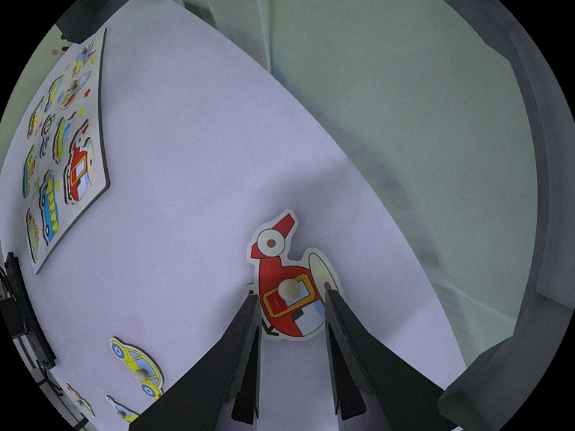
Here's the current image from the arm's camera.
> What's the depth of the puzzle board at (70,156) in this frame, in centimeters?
Its depth is about 12 cm.
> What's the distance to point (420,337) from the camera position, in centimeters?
12 cm or so.
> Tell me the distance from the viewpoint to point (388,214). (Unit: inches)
The camera is 5 in from point (388,214).
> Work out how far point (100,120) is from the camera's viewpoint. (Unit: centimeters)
Maybe 12 cm.
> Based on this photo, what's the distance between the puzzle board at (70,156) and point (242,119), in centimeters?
About 19 cm, straight-line.
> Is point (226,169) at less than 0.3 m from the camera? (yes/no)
yes
